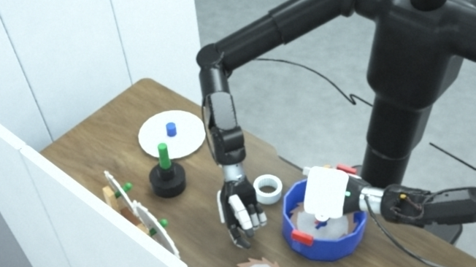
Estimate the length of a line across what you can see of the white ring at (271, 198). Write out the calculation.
Actual size ≈ 7.5 cm
Edge pixels: (267, 175), (267, 204)
Apparent size = 204 − 175 = 29 px
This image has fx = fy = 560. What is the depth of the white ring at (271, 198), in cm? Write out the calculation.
Depth = focal length × actual size / apparent size = 560 × 7.5 / 29 = 144.8 cm
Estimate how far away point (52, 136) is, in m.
2.03
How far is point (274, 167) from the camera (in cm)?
145.8
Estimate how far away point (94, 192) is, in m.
1.45
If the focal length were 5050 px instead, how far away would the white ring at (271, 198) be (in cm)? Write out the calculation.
Depth = focal length × actual size / apparent size = 5050 × 7.5 / 29 = 1306.0 cm
